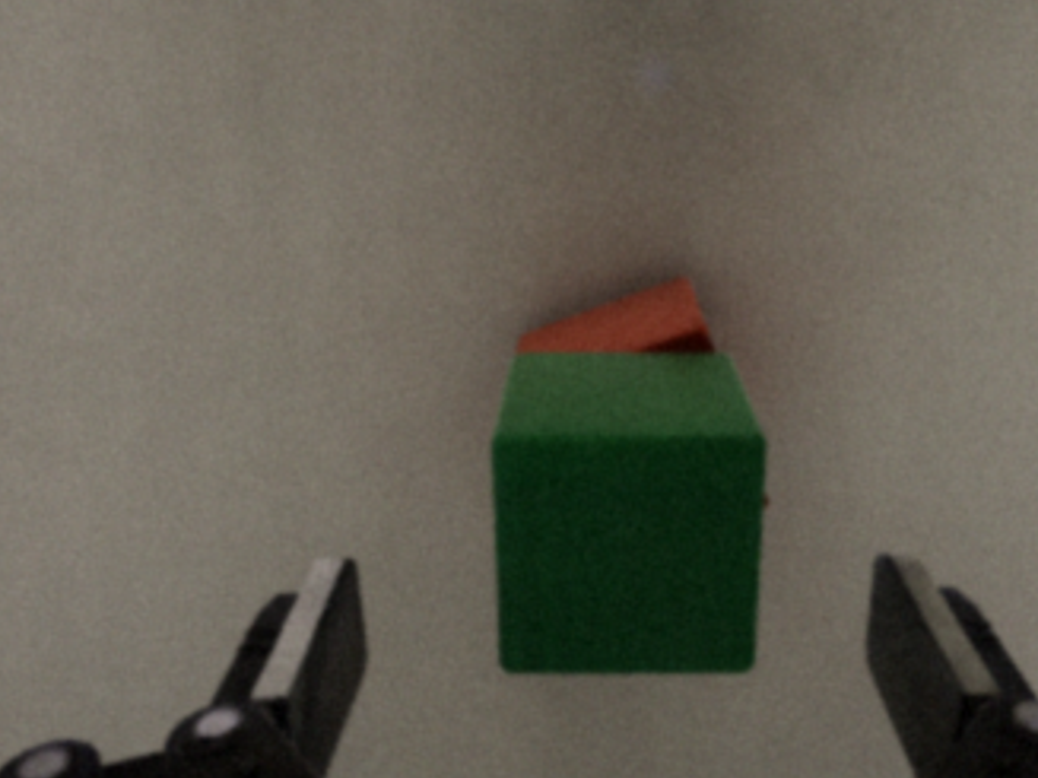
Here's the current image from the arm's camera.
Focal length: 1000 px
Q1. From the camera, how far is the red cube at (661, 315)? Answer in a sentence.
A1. That's 242 millimetres.

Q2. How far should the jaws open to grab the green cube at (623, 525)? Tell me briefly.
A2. Somewhere near 49 millimetres.

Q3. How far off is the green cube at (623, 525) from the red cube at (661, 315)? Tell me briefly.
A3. Looks like 72 millimetres.

